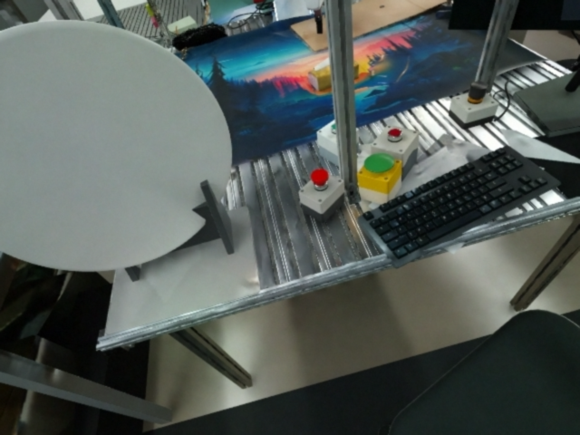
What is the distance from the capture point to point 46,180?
45.3 centimetres

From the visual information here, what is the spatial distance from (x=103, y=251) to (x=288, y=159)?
46.4 cm

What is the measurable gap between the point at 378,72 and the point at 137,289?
0.906 meters

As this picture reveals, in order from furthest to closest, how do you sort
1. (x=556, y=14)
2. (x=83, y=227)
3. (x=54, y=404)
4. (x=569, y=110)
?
(x=54, y=404) > (x=569, y=110) > (x=556, y=14) > (x=83, y=227)

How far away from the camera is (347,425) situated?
1.055 m

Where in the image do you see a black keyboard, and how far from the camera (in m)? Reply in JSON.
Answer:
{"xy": [407, 216], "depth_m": 0.607}

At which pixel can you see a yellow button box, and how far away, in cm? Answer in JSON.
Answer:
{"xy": [378, 188], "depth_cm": 63.4}

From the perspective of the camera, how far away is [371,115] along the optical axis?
86.6 cm

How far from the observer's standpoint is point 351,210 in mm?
677

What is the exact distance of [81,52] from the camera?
0.400 m

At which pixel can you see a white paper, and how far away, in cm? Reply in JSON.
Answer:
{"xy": [529, 150], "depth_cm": 68.2}

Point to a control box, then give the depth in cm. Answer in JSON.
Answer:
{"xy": [474, 105], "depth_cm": 73.7}

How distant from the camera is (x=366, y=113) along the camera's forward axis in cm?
87.5

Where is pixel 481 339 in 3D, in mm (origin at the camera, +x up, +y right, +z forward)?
(-433, 682, 1142)

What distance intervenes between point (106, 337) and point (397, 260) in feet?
1.770

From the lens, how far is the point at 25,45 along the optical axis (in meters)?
0.372

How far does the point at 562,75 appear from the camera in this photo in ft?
2.709

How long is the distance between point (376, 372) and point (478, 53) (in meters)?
1.083

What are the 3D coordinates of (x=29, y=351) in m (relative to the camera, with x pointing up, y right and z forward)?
(-0.389, -0.757, 0.934)

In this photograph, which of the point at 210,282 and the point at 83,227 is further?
the point at 210,282

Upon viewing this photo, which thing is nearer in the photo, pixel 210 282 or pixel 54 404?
pixel 210 282
